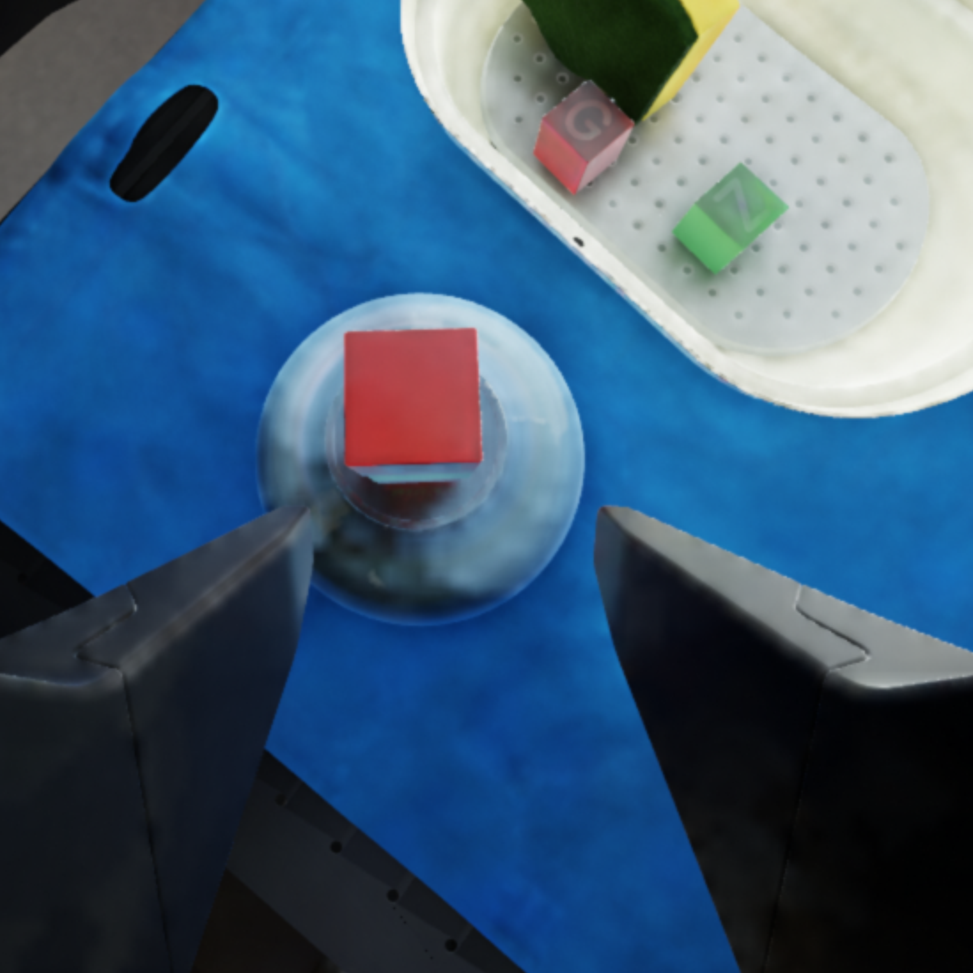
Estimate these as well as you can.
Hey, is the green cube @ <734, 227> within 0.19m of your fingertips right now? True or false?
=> false
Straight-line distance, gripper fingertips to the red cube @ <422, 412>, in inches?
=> 1.7in
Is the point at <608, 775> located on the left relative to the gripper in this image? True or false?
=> false
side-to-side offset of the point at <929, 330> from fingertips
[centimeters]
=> right by 22.2cm
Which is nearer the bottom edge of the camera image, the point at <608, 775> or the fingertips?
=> the point at <608, 775>
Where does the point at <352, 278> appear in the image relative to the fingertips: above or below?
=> above
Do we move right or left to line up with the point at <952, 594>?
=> right
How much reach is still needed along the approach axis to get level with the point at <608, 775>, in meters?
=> 0.129m
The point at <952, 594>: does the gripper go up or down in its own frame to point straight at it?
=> down
